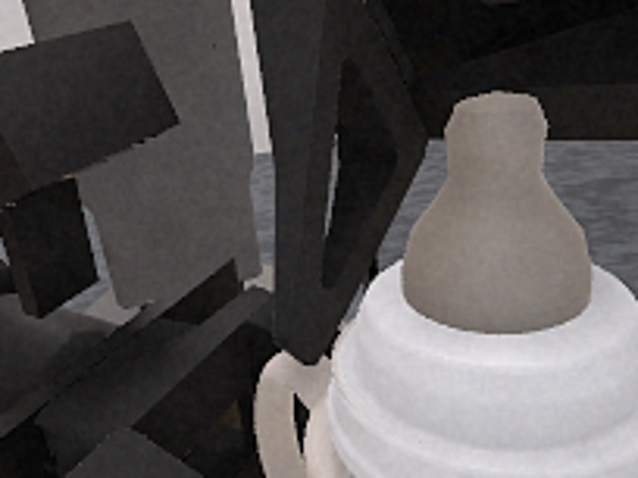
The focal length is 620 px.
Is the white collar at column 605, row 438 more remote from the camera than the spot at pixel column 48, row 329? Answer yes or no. no
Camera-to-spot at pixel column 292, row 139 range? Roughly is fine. 5 in
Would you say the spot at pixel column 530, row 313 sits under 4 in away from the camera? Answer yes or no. yes
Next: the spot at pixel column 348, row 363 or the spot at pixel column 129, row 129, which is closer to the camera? the spot at pixel column 348, row 363
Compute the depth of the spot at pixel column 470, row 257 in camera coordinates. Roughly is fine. 3 in
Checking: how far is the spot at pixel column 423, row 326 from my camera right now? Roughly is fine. 3 in
